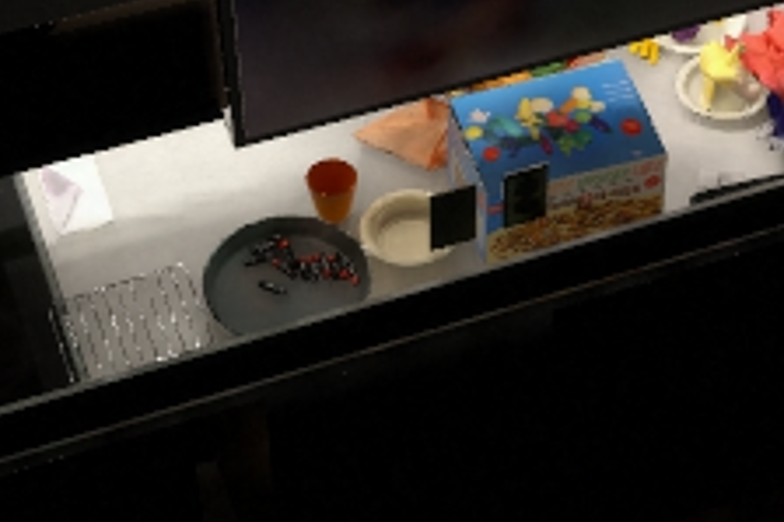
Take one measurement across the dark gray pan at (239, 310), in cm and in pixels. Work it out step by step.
Real span ≈ 24.3 cm
Edge pixels: (203, 292), (359, 246)
Span in pixels = √((359 − 203)² + (292 − 246)²) = 163 px
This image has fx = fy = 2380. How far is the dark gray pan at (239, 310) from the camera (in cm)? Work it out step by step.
Depth = focal length × real span / span in pixels = 2380 × 24.3 / 163 = 354.8 cm
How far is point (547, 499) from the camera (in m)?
3.996
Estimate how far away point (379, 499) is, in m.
3.761
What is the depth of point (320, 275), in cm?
357.7
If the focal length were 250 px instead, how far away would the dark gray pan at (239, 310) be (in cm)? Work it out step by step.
Depth = focal length × real span / span in pixels = 250 × 24.3 / 163 = 37.3 cm
